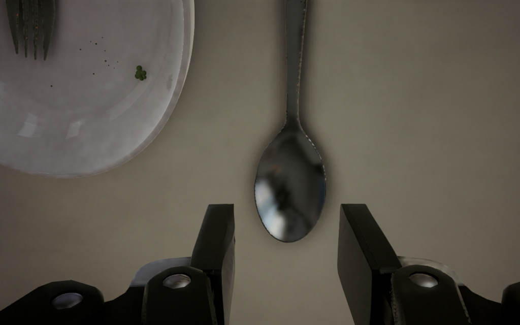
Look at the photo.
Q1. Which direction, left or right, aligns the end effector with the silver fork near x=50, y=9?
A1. Left

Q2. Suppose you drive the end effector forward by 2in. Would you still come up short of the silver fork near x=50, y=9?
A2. Yes

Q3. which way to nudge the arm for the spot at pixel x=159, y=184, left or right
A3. Left

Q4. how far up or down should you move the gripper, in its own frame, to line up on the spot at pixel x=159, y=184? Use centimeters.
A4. 4.2cm down

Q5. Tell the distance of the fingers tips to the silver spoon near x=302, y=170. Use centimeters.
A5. About 13.1cm

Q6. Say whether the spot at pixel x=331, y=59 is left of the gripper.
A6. No

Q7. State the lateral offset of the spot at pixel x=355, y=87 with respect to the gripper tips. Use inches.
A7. 1.6in to the right

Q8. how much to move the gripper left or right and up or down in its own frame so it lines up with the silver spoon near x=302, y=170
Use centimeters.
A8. 1.6cm to the right / 2.3cm down

